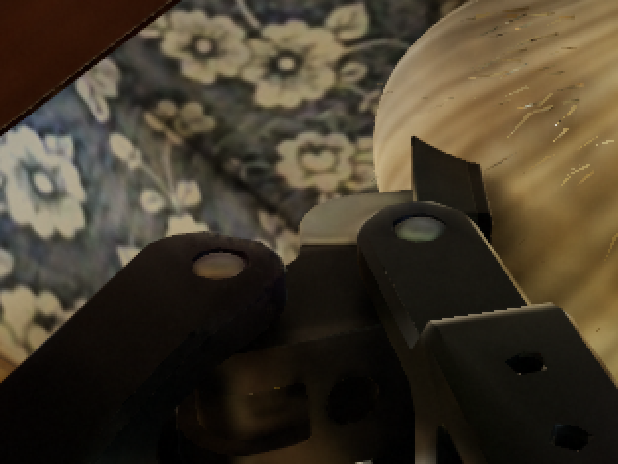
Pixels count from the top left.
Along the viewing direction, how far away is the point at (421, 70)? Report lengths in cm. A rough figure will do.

The point at (421, 70) sits about 15 cm away.

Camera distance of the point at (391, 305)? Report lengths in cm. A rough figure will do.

About 11 cm from the camera.

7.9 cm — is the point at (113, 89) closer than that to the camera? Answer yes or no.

No

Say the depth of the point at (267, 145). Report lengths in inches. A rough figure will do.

8 in from the camera.

